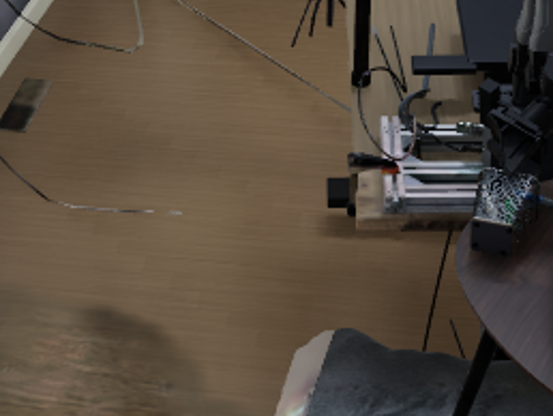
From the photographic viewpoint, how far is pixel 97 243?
4.275 metres

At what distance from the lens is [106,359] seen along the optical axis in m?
3.892

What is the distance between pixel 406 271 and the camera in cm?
417.7

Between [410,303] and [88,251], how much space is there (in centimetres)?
84.0

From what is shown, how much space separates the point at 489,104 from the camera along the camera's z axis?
2738 millimetres

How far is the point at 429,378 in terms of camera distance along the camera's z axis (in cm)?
313.1

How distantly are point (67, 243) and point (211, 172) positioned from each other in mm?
493

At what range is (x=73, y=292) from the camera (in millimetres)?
4103

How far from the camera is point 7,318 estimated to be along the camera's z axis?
4.018m

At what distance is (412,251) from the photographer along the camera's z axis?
4.245 meters

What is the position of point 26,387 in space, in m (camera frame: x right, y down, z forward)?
(-0.580, 0.416, 3.809)

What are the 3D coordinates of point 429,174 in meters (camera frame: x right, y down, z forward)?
(0.287, -0.062, 3.116)

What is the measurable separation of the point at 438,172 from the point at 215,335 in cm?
103.1

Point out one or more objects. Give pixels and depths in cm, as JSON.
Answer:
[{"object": "mesh pen holder", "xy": [502, 236], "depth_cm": 258.8}]
